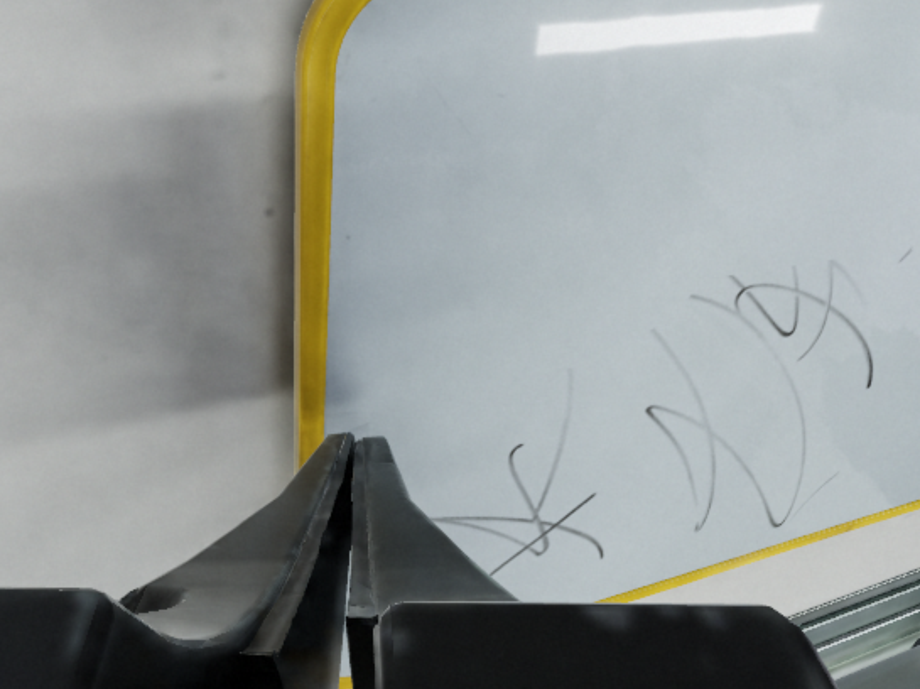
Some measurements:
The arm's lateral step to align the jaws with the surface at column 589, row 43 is 0.043 m right.
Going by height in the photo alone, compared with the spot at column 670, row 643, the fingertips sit higher.
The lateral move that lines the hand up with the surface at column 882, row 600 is 0.261 m right.
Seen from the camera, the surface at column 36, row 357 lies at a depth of 0.138 m.
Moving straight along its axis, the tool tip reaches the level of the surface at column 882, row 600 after 0.076 m.
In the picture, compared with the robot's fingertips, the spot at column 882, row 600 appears lower.
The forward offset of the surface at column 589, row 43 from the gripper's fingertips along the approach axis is 0.047 m.
